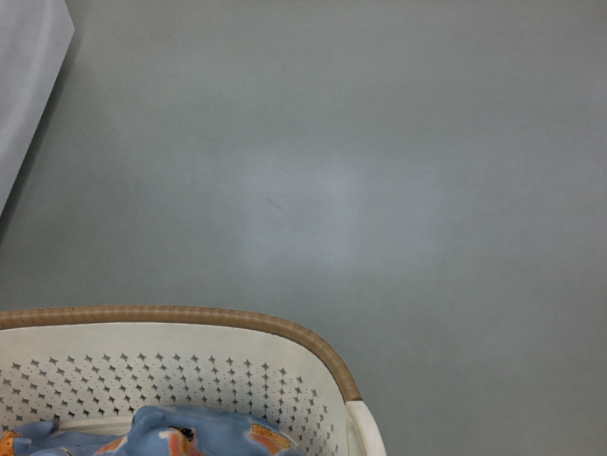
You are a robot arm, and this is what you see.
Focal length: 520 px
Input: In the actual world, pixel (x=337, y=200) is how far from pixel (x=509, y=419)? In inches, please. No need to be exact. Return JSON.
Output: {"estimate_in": 11}
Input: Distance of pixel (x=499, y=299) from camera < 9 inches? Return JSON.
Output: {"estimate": false}
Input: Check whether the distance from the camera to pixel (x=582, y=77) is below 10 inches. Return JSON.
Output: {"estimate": false}
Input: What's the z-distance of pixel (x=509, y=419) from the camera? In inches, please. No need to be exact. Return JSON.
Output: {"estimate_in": 17}
